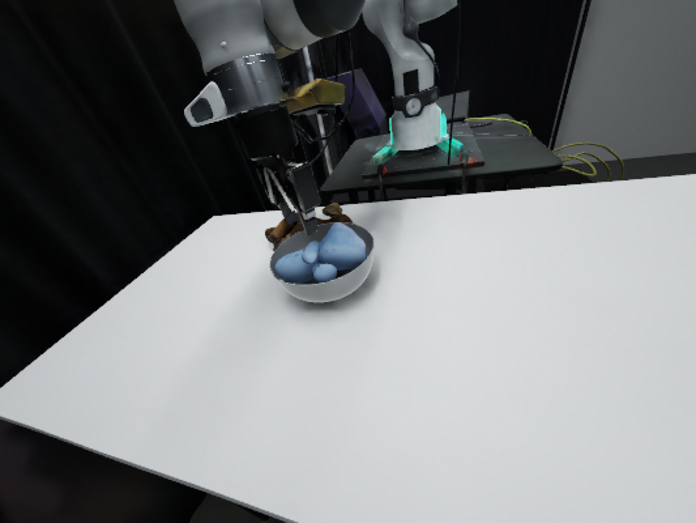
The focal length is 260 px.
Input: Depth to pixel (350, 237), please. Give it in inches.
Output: approx. 16.4 inches
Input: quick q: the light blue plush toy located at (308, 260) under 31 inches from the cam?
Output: yes
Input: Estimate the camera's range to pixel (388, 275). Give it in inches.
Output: approx. 17.4 inches
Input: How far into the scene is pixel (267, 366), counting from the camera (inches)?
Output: approx. 13.5 inches
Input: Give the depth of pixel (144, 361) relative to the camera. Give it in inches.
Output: approx. 15.2 inches
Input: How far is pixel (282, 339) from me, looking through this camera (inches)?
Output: approx. 14.7 inches
